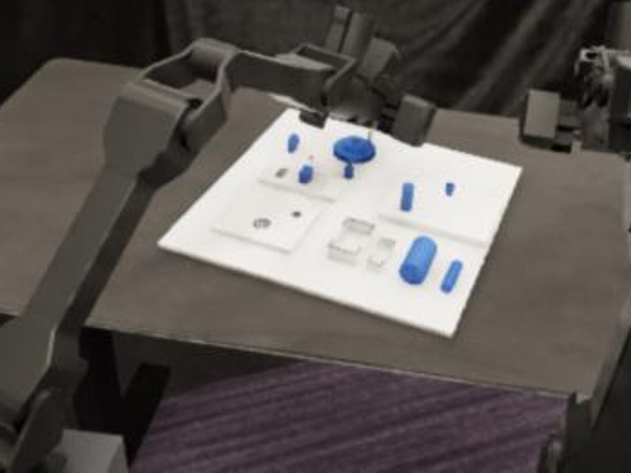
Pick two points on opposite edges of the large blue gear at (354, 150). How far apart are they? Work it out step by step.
True span ≈ 6.2 cm
Edges: (333, 150), (375, 150)
Span in the image = 375 - 333 = 42 px
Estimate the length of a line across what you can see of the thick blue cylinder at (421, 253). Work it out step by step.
True span ≈ 6.5 cm
Edges: (407, 282), (430, 237)
Span in the image = √((430 - 407)² + (282 - 237)²) = 51 px
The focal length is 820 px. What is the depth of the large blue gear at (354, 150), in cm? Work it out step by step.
Depth = focal length × true span / span in the image = 820 × 6.2 / 42 = 121.0 cm
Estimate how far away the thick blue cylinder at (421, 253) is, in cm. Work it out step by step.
Depth = focal length × true span / span in the image = 820 × 6.5 / 51 = 104.5 cm
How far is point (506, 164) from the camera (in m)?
1.25
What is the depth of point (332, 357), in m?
0.90
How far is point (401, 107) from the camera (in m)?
1.07
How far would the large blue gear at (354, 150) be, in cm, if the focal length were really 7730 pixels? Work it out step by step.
Depth = focal length × true span / span in the image = 7730 × 6.2 / 42 = 1141.1 cm
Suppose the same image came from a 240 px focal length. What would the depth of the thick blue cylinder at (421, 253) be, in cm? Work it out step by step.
Depth = focal length × true span / span in the image = 240 × 6.5 / 51 = 30.6 cm
